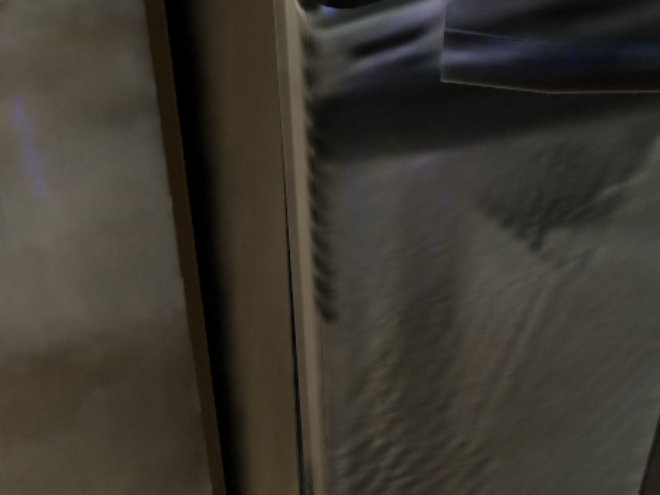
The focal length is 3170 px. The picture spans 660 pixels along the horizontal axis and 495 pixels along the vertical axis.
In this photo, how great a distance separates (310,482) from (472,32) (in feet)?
1.010

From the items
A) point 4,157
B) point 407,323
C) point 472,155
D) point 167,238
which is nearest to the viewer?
point 472,155

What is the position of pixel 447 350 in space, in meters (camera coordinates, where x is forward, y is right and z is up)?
(0.766, 0.028, -0.025)

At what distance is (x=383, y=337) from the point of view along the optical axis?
743 mm

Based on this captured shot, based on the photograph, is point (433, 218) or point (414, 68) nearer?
point (414, 68)

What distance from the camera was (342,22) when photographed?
1.902 feet

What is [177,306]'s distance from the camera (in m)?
0.928

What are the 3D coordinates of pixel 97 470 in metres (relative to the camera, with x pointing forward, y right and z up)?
(1.038, -0.076, -0.073)

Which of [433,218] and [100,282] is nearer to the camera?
[433,218]

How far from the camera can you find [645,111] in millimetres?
668

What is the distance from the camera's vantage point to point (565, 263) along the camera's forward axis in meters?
0.738

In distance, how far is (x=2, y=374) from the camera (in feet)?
3.057

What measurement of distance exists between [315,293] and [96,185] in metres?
0.136

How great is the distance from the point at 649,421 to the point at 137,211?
6.03 inches

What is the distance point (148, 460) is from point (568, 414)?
9.30 inches

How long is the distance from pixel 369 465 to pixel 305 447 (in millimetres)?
33

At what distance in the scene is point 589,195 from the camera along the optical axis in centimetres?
70.2

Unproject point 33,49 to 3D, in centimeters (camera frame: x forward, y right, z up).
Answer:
(74.6, -7.0, 4.7)

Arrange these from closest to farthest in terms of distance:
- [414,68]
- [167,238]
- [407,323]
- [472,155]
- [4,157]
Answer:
[414,68] < [472,155] < [407,323] < [4,157] < [167,238]

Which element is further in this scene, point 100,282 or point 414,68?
point 100,282

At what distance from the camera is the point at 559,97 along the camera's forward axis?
646 mm

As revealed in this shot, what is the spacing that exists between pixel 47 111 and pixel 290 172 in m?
0.121

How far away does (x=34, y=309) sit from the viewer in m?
0.894
